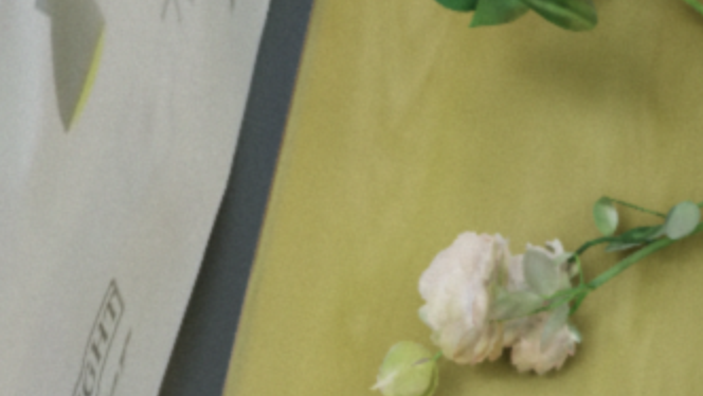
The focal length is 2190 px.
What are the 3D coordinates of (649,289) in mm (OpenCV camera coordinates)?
(161, 49, 1187)

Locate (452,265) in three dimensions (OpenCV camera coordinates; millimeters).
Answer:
(51, 34, 1110)

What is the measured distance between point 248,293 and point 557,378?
17.9 cm

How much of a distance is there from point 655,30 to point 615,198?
0.372 ft

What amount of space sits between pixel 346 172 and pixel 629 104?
0.543 feet

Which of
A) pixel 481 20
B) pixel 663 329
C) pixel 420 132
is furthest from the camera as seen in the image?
pixel 420 132

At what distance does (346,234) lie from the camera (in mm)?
1228

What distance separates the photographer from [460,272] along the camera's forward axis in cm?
110.9

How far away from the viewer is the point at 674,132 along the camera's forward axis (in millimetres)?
1235

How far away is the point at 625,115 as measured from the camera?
4.082 ft

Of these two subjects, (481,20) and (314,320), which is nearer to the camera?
(481,20)

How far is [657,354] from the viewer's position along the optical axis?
1.167 metres

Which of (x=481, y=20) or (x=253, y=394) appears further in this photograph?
(x=253, y=394)

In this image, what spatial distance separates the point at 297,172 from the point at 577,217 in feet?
0.531

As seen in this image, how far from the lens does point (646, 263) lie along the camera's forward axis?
1195mm

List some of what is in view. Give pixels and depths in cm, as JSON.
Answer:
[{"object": "cream rose", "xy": [500, 5], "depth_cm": 108.9}, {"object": "pink peony spray", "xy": [473, 301], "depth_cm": 110.2}]

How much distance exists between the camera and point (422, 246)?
1.218m

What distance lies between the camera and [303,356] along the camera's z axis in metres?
1.193
